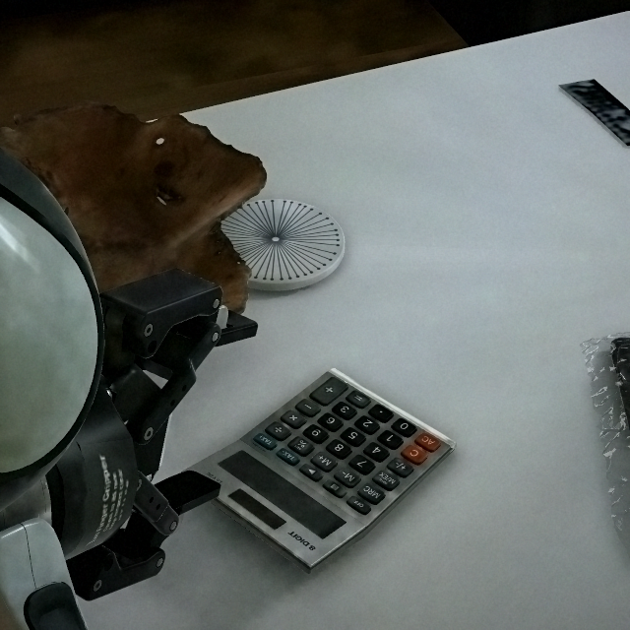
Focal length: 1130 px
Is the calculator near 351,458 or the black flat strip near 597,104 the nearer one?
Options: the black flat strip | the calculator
the calculator
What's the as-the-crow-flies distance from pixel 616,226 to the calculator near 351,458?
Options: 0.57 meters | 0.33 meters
0.33 meters
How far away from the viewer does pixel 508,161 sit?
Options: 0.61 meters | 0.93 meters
0.93 meters
